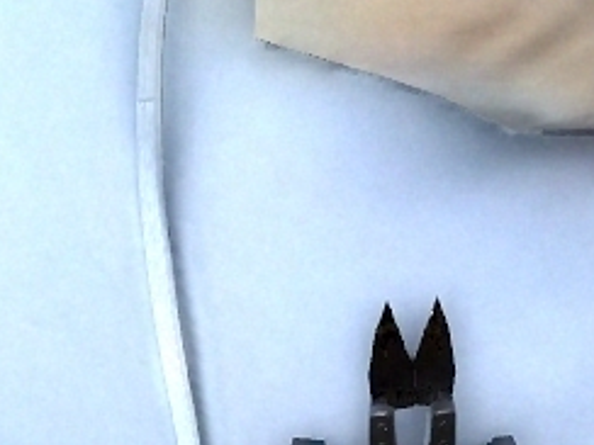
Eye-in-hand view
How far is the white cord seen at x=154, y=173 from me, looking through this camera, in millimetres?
roughly 99 millimetres
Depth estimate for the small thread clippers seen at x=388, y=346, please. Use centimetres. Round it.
roughly 10 centimetres
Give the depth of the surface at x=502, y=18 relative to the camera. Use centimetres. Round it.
roughly 6 centimetres
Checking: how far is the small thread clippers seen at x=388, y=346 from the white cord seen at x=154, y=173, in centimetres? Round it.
roughly 7 centimetres
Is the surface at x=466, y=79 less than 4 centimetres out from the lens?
no
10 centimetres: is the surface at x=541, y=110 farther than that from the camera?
no
